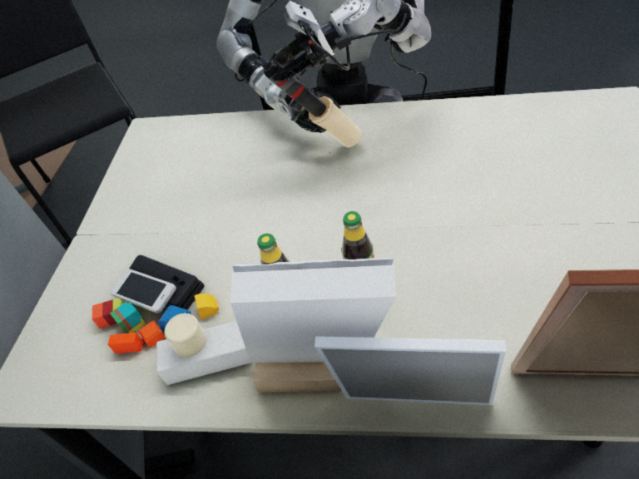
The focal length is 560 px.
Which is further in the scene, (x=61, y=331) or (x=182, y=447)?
(x=182, y=447)

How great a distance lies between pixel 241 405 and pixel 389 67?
2.259m

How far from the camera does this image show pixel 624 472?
1436mm

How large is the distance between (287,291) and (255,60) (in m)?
0.851

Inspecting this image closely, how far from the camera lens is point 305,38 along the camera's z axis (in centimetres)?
100.3

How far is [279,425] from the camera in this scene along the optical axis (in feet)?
2.797

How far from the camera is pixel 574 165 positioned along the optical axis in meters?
1.103

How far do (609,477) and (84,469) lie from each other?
1290 millimetres

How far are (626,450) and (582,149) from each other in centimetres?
85.1

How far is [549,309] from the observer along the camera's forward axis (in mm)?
551

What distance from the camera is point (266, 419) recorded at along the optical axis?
0.862m

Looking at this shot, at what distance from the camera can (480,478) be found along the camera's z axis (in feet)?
4.863

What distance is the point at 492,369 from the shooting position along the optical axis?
683 mm

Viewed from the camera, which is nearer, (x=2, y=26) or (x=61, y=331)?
(x=61, y=331)

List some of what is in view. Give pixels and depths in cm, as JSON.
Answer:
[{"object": "tan cup", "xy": [336, 122], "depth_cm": 115.0}, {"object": "multicoloured toy block", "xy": [128, 318], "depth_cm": 98.4}, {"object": "chair", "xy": [70, 106], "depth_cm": 212.1}]

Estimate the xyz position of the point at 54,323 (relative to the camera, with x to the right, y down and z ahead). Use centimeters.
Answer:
(-49.6, 15.7, 105.6)

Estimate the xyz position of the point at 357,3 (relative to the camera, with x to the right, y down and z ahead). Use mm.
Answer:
(67, -414, 991)

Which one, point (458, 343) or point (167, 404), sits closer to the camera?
point (458, 343)
